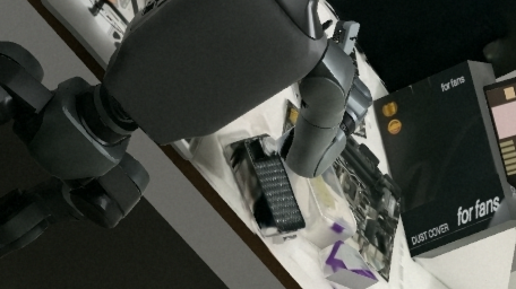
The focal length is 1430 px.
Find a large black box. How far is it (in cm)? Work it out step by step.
Pixel: (448, 115)
Opposite edges: (427, 77), (474, 242)
Size in the image = sqrt((474 - 427)**2 + (242 - 77)**2) = 172 px
Real size ~ 34.3 cm
Distance from the camera = focal length * real size / size in the image = 1430 * 34.3 / 172 = 285.2 cm
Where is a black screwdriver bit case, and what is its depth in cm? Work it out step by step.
Pixel: (282, 213)
Opposite edges: (247, 137), (283, 234)
Size in the image = sqrt((283 - 247)**2 + (234 - 137)**2) = 103 px
Real size ~ 17.2 cm
Distance from the camera = focal length * real size / size in the image = 1430 * 17.2 / 103 = 238.8 cm
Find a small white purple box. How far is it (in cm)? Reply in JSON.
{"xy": [343, 268], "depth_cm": 250.4}
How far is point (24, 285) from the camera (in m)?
2.943
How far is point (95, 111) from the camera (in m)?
2.080
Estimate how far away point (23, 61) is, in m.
2.112
